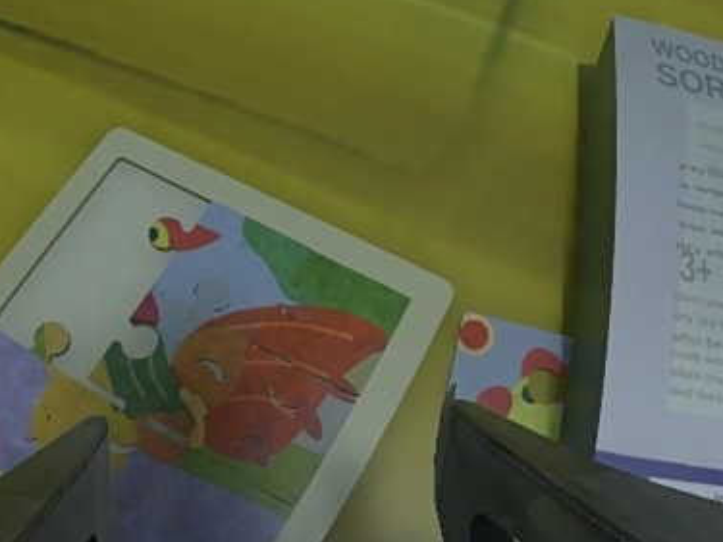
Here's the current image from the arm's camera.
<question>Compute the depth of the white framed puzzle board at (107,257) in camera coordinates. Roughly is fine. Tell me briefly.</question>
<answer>0.19 m or so.</answer>
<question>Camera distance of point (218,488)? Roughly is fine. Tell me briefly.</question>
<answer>Somewhere near 0.16 m.</answer>
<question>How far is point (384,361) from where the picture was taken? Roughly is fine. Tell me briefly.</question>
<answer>It's 0.18 m away.</answer>
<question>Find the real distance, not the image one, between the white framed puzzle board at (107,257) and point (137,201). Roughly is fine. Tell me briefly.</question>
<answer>Around 0.02 m.</answer>
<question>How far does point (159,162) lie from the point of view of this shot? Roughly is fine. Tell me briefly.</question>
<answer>Roughly 0.20 m.</answer>
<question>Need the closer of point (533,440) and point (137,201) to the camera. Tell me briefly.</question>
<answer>That's point (533,440).</answer>
